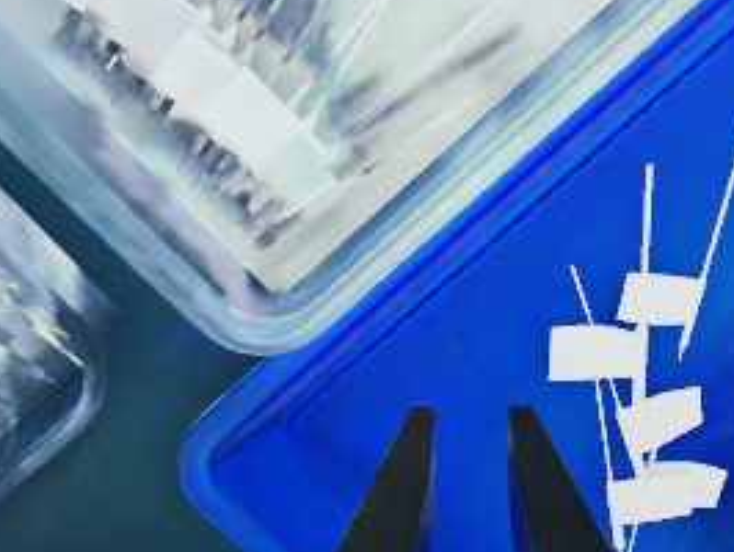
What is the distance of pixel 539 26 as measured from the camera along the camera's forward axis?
14.8 centimetres

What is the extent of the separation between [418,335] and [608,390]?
2.64 inches

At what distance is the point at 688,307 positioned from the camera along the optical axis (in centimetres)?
20.5

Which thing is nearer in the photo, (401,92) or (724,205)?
(401,92)

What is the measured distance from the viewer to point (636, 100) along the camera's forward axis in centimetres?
18.9

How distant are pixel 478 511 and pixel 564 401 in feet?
0.166

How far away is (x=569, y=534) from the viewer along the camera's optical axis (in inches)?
3.68

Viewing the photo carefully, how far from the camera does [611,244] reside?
0.673 ft

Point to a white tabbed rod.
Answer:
(638,293)

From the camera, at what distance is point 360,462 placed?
0.778 ft

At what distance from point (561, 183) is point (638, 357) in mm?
62

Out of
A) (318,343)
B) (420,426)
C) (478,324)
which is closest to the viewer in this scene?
(420,426)

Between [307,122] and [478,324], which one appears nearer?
[307,122]

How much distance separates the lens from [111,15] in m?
0.149

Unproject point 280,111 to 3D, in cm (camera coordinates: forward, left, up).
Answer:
(15.2, 1.9, 3.7)

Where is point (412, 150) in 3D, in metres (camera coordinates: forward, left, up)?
(0.160, -0.011, 0.030)

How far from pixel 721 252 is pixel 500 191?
0.084 meters

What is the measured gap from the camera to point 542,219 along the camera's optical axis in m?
0.206
